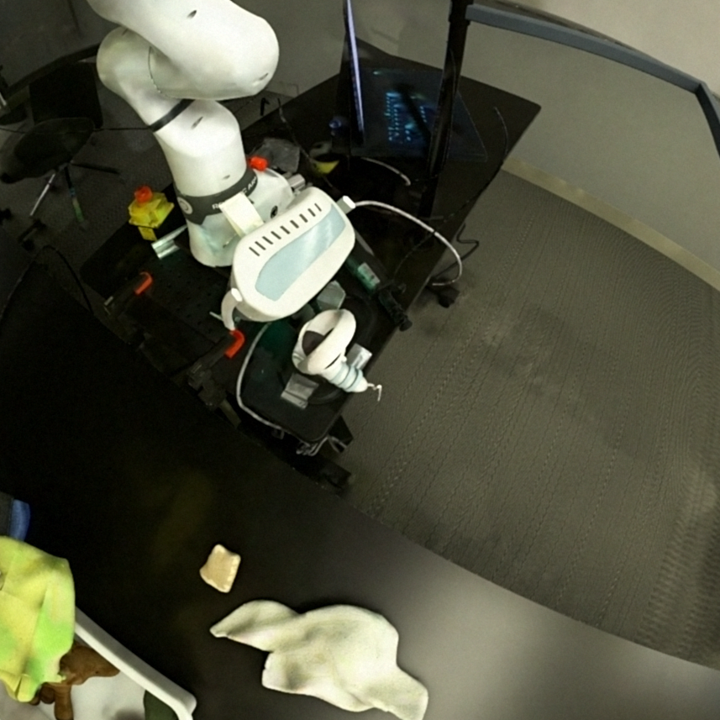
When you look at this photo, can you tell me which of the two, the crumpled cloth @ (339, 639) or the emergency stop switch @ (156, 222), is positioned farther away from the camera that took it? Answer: the emergency stop switch
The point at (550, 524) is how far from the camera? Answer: approx. 1.244 m
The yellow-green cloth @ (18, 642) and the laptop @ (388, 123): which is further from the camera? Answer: the laptop
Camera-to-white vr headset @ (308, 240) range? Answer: approx. 0.462 m
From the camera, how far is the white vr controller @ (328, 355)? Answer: approx. 0.462 m
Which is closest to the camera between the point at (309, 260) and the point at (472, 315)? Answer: the point at (309, 260)
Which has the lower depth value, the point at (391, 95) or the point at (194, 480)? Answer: the point at (194, 480)
